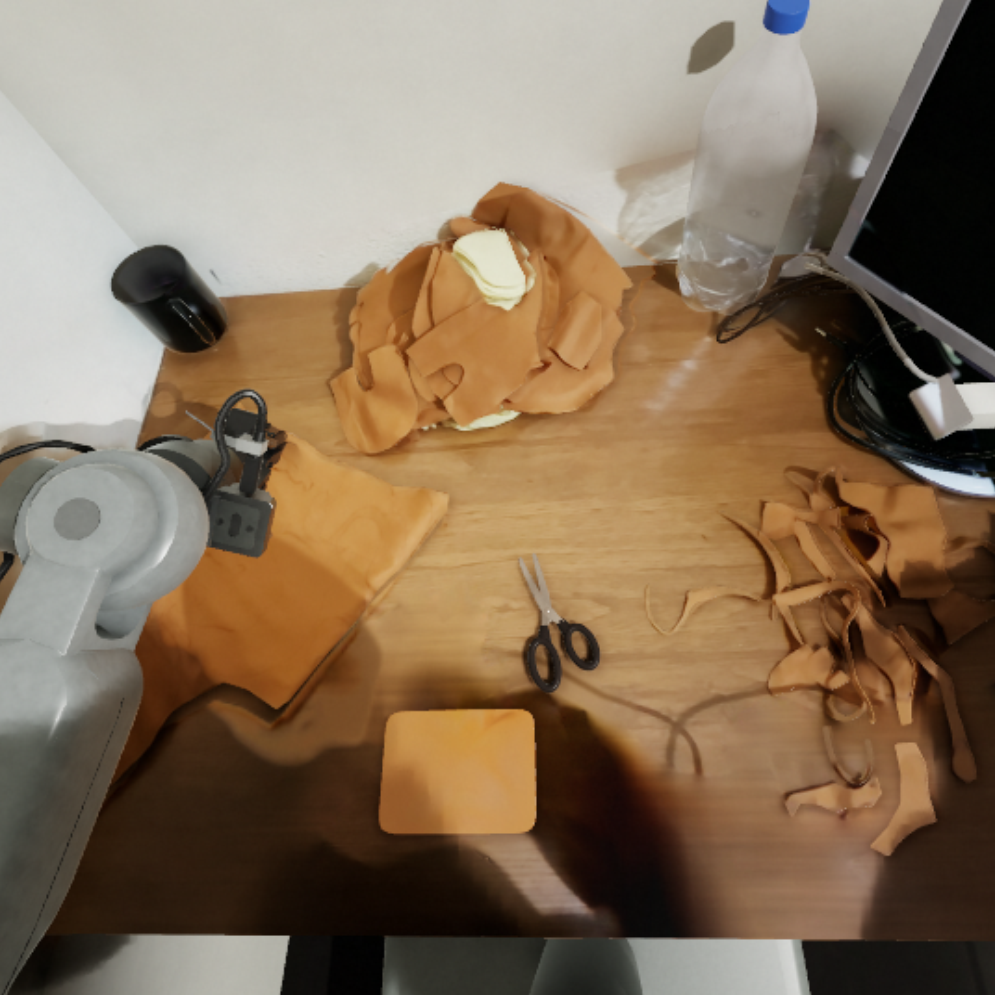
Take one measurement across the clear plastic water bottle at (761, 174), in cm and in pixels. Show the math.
Real size ≈ 9.8 cm
Edge pixels: (696, 153), (798, 187)
Apparent size = √((798 − 696)² + (187 − 153)²) = 108 px
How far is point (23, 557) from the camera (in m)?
0.36
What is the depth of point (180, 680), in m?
0.62
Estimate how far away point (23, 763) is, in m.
0.32
